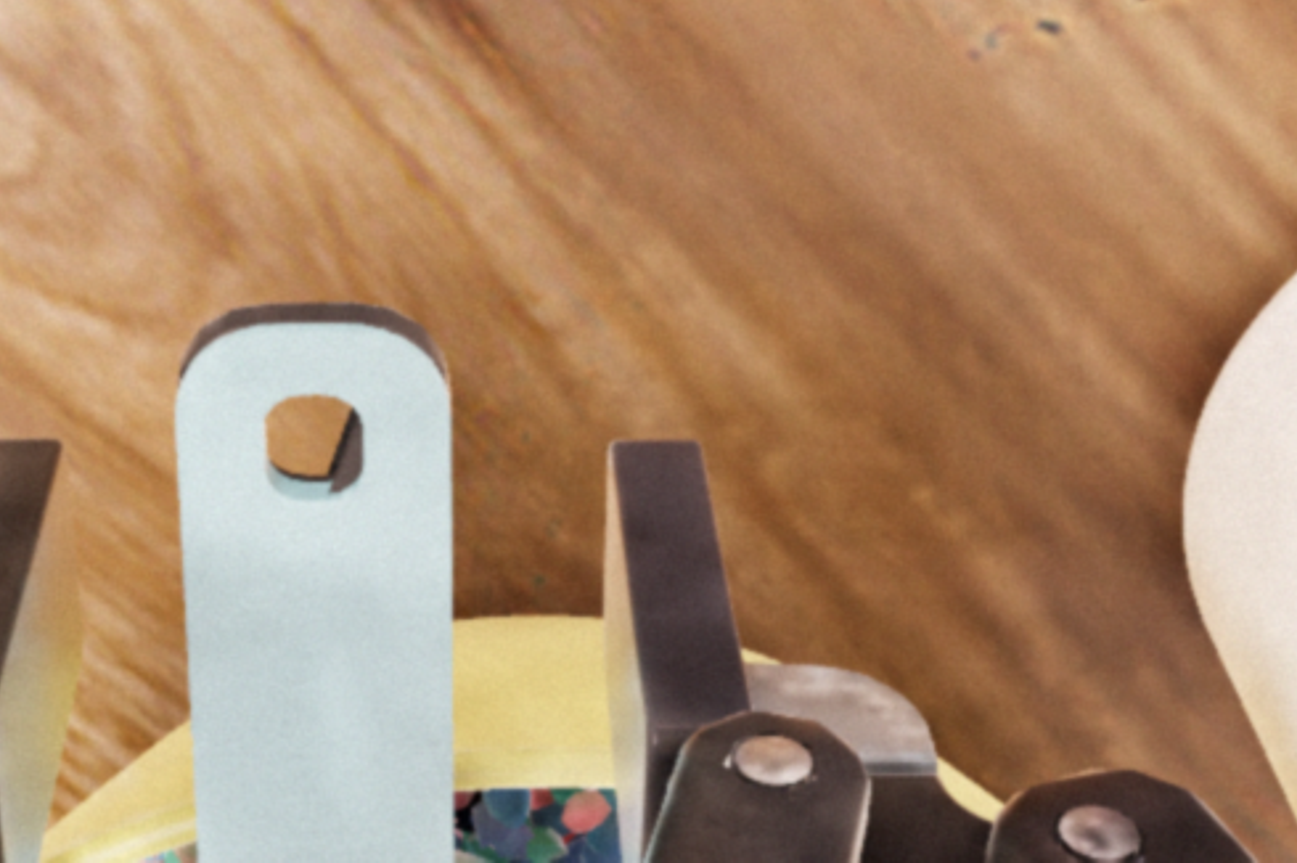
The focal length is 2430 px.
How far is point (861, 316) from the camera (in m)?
0.27
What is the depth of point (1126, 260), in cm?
26.2
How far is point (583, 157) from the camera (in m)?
0.26
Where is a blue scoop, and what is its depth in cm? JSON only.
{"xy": [292, 742], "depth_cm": 20.0}
